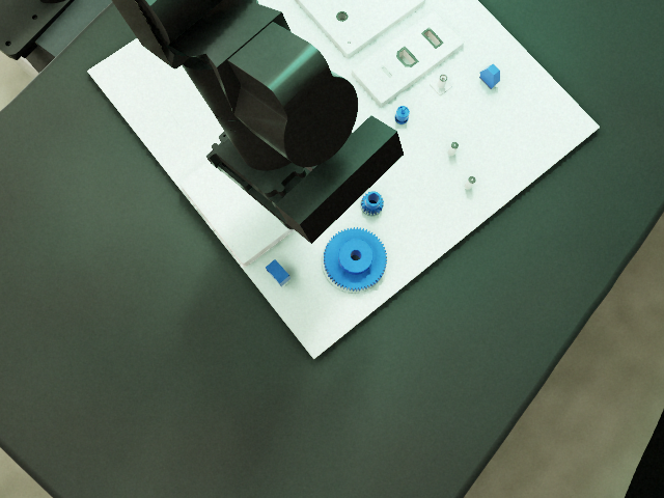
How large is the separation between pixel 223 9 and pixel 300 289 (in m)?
0.296

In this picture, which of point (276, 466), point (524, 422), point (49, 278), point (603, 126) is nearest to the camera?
point (276, 466)

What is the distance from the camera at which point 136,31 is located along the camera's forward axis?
1.175ft

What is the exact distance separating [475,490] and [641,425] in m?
0.385

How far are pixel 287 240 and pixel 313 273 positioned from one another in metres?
0.042

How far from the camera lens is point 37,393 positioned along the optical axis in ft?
1.890

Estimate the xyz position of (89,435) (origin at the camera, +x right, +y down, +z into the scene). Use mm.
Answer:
(-223, 171, 568)

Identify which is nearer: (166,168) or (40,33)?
(166,168)

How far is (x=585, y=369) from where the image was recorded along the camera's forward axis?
4.336 ft

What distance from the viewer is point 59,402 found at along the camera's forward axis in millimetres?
575

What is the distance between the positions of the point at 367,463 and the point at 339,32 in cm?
43.8

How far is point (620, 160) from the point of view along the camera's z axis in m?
0.636

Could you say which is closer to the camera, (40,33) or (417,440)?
(417,440)

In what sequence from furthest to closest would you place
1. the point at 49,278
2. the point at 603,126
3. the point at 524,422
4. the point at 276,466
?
the point at 524,422 → the point at 603,126 → the point at 49,278 → the point at 276,466

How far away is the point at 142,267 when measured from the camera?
0.607 metres

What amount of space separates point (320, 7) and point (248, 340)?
1.183 feet

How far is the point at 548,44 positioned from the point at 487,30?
70 mm

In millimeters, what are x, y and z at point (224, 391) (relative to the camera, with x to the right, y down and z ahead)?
(-101, 134, 580)

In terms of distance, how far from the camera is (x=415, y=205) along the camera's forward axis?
617 mm

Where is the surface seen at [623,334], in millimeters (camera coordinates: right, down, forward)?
(642, 189, 1340)

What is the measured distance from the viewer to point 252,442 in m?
0.569

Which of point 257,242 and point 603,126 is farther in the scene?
point 603,126

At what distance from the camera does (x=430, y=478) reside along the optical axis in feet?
1.836
